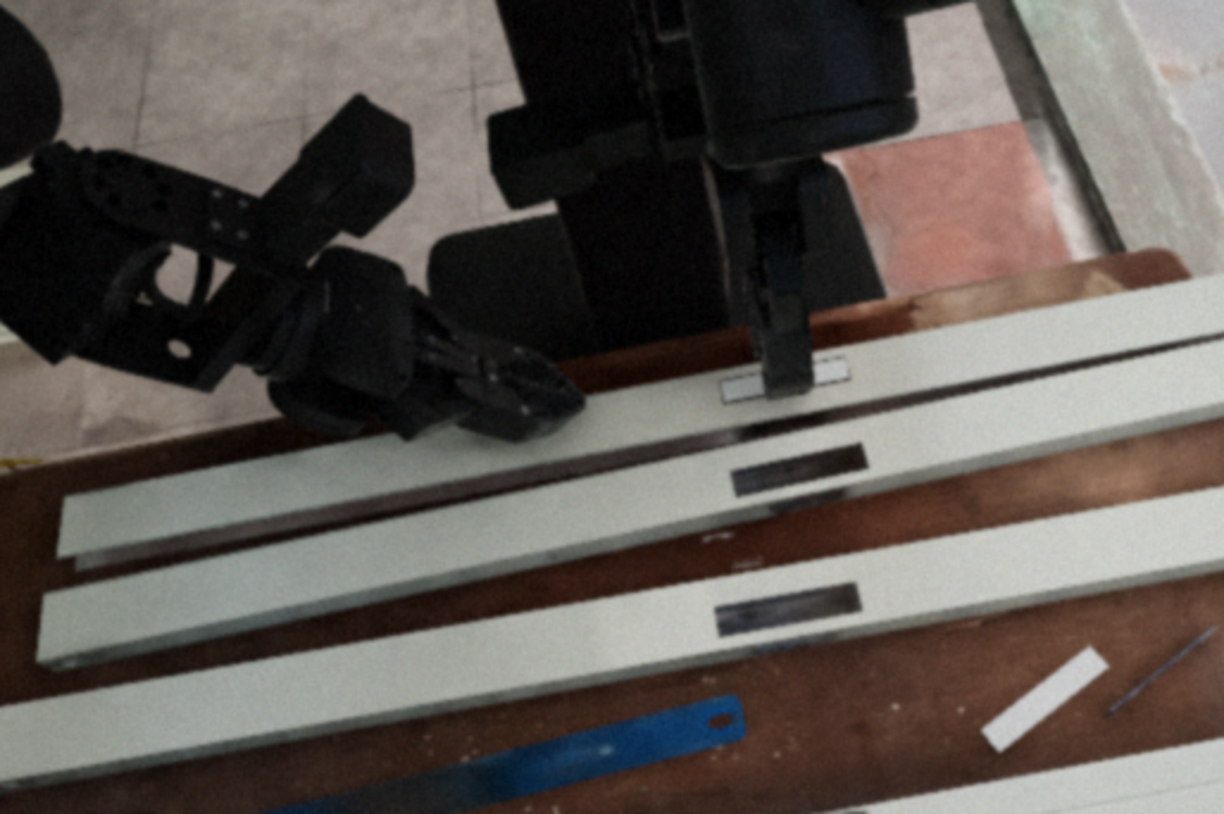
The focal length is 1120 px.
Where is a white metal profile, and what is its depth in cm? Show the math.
Pixel: (906, 453)
Edge pixels: (759, 437), (776, 513)
Size in pixels = √((776 - 759)² + (513 - 437)²) = 78 px
Actual size ≈ 4.4 cm
Distance from the camera = focal length × actual size / size in pixels = 1120 × 4.4 / 78 = 63.2 cm
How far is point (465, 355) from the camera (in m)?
0.59
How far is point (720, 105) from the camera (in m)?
0.38
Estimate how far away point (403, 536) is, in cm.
62.5
